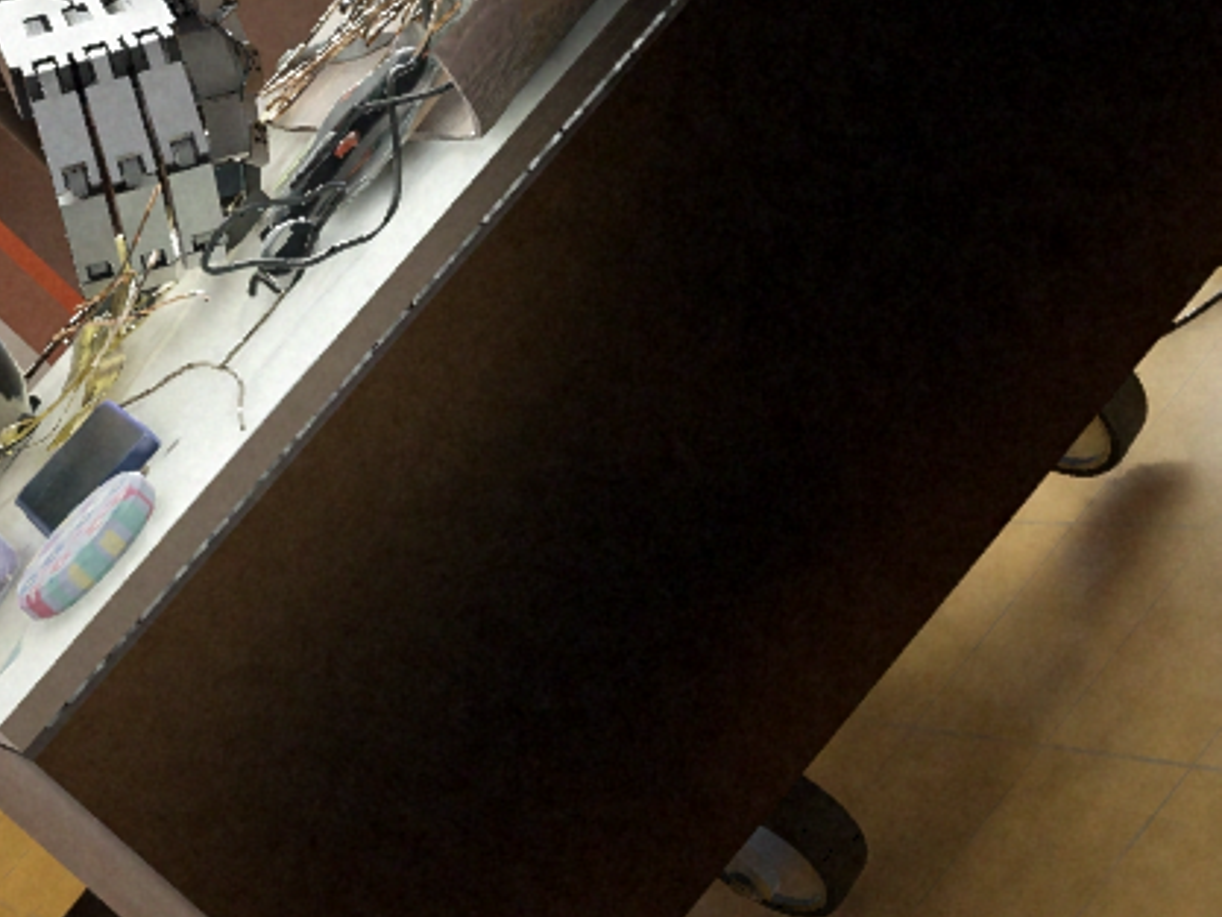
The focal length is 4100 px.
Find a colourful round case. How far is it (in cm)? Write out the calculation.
Location: (112, 505)
Endpoints: (23, 609), (149, 483)
Apparent size = √((149 − 23)² + (609 − 483)²) = 178 px
Real size ≈ 9.2 cm
Depth = focal length × real size / apparent size = 4100 × 9.2 / 178 = 211.9 cm
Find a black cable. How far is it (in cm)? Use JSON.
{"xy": [288, 247], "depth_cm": 224.6}
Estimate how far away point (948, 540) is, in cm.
217.6
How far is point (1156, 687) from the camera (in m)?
2.713
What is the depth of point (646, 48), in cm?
212.3
